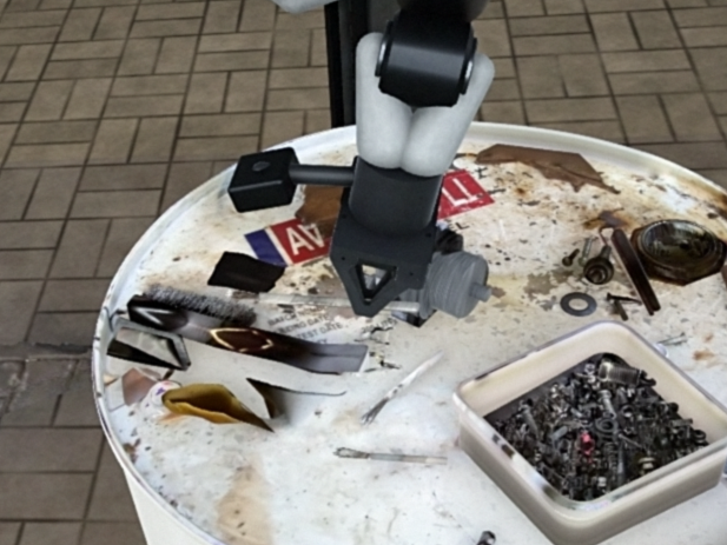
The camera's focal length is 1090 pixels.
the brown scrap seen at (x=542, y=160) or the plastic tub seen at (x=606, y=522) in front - the plastic tub
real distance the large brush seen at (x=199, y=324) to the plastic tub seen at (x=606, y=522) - 14 inches
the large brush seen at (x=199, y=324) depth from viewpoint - 35 inches
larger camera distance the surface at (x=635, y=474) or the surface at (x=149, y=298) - the surface at (x=149, y=298)
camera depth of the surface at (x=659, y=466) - 30 inches
